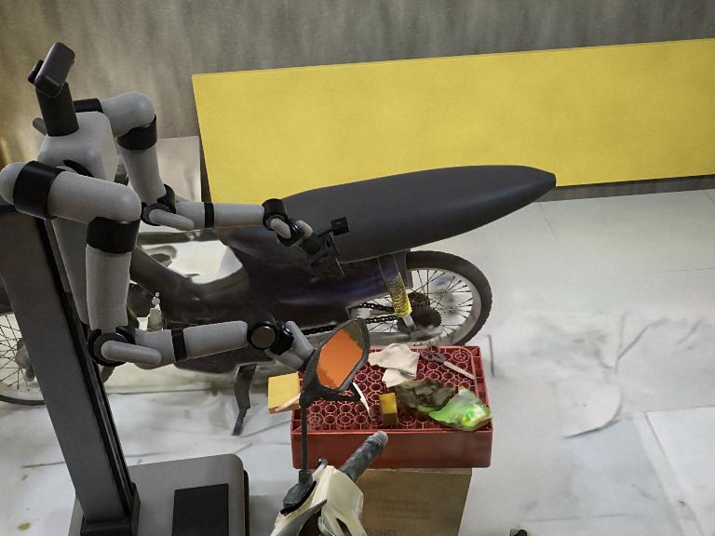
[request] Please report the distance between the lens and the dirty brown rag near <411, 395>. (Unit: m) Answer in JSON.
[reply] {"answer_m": 1.92}
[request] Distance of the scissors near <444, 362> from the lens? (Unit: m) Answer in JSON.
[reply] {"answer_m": 2.08}
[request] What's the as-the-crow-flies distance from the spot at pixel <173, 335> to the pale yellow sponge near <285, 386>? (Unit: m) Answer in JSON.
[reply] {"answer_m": 0.48}
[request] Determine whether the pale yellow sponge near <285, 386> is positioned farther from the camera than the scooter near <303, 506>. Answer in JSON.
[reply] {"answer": true}
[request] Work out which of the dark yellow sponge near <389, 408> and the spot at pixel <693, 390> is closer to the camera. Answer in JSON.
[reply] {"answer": "dark yellow sponge near <389, 408>"}
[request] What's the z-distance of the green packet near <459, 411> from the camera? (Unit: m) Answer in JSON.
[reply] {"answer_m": 1.89}
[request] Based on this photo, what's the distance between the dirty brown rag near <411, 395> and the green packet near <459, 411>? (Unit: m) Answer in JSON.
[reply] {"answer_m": 0.12}
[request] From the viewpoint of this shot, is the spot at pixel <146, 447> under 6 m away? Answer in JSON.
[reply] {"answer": true}
